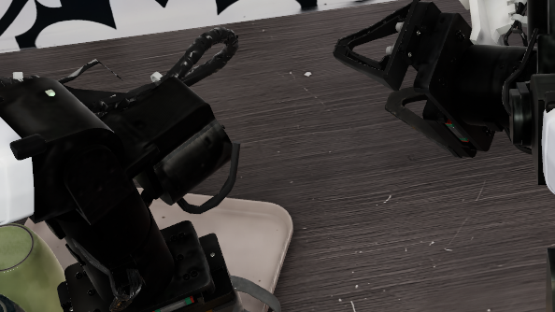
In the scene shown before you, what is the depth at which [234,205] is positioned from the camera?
1.185m

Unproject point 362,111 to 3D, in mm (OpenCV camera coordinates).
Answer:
(91, -48, 1273)

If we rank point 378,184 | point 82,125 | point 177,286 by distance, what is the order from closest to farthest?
point 82,125 → point 177,286 → point 378,184

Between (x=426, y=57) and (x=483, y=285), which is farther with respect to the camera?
(x=483, y=285)

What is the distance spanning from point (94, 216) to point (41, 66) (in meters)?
0.664

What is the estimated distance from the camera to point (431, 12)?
847 millimetres

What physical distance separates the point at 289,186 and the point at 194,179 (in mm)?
396

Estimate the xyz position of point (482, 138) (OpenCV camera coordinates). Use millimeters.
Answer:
(154, -13, 887)

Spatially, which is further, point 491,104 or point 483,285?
point 483,285

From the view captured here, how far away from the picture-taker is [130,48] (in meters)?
1.397

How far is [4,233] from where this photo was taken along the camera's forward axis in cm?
106.6

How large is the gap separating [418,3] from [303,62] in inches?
19.58

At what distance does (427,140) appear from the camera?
48.43 inches

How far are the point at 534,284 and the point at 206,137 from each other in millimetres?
413

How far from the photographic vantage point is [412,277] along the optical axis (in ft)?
3.635

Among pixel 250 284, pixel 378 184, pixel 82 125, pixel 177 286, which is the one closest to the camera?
pixel 82 125

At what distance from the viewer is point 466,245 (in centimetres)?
112.7

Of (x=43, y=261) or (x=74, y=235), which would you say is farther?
(x=43, y=261)

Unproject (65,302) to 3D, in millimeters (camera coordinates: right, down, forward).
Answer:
(-158, 109, 896)

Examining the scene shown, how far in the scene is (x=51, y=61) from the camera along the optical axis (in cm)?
139.7

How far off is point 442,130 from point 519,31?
92 millimetres

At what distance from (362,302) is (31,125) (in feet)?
1.511

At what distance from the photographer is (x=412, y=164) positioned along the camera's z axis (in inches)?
47.60
